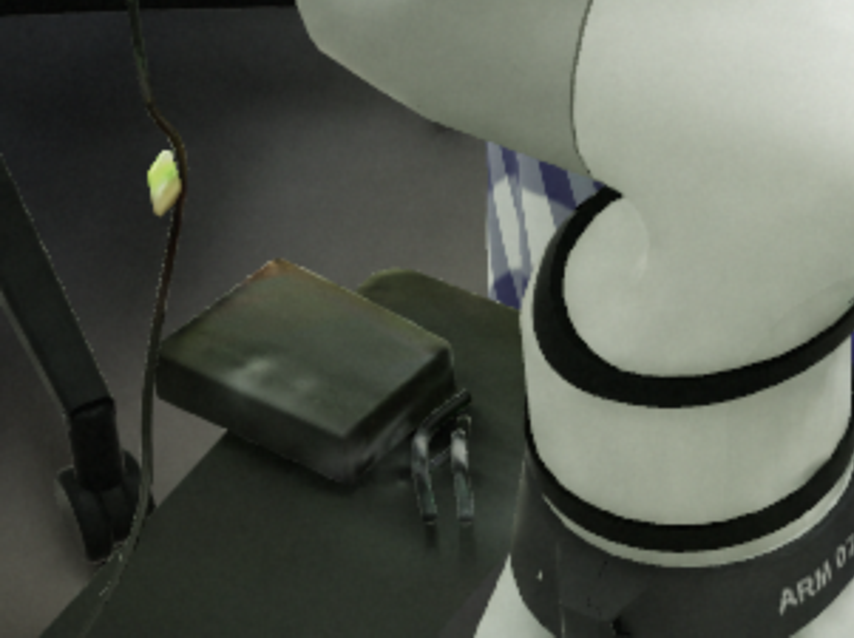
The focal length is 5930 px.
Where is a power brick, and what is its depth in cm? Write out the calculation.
Position in the image: (364, 381)
Edges: (267, 447), (346, 289)
Size in the image = √((346 − 267)² + (447 − 289)²) = 177 px
Physical size ≈ 7.2 cm
Depth = focal length × physical size ÷ size in the image = 5930 × 7.2 ÷ 177 = 241.2 cm
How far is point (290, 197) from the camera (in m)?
3.522
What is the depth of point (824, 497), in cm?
199.1
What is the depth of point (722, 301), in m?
1.881
